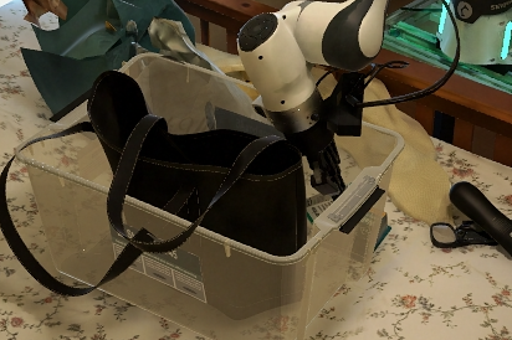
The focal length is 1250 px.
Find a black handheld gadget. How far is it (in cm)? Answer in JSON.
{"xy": [475, 206], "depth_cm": 216.8}
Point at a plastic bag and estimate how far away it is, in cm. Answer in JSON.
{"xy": [165, 37], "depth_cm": 223.3}
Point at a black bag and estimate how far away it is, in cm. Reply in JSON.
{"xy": [231, 175], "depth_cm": 184.4}
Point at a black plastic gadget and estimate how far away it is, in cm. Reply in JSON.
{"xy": [450, 237], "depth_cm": 216.9}
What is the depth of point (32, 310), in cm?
208.1
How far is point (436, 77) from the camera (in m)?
2.419
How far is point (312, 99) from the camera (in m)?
1.917
